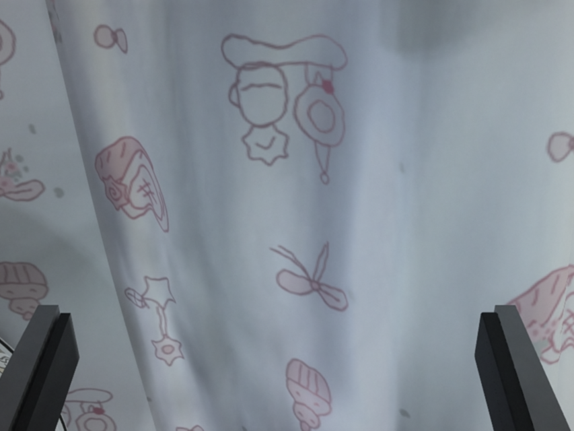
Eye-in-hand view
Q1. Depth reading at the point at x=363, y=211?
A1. 23.6 cm.

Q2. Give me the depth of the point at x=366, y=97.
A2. 21.8 cm.

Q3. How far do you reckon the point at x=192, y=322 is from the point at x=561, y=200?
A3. 16.7 cm.

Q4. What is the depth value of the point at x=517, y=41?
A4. 18.8 cm.

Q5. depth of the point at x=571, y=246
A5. 22.4 cm.

